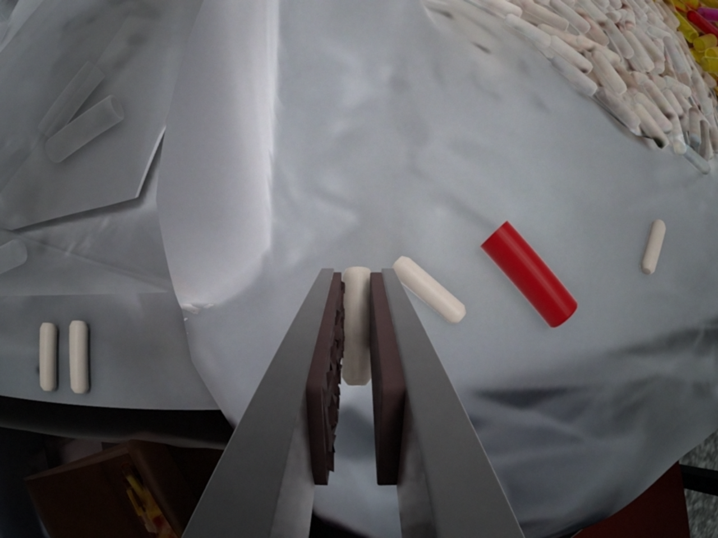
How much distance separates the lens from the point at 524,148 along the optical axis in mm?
155

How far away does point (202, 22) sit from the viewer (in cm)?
2.4

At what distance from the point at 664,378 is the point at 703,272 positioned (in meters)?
0.073

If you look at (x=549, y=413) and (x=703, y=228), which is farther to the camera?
(x=703, y=228)

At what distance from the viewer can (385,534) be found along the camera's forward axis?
0.323 ft

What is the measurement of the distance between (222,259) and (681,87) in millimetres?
302

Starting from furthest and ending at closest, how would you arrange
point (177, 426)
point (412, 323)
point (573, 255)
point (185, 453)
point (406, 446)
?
point (185, 453) → point (177, 426) → point (573, 255) → point (412, 323) → point (406, 446)

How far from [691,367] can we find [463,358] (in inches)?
5.06

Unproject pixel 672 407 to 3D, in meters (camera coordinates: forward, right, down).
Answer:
(0.112, 0.144, 0.064)

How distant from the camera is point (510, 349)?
0.129 m

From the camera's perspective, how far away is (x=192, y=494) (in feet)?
0.723

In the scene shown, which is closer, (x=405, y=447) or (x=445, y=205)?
(x=405, y=447)

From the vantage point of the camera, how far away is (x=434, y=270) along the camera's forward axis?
0.138m

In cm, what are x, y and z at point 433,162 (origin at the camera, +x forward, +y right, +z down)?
(15.2, 3.3, -4.7)

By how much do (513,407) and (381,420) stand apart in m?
0.101

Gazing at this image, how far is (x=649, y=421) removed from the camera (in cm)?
11.1

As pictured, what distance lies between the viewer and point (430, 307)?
134 millimetres
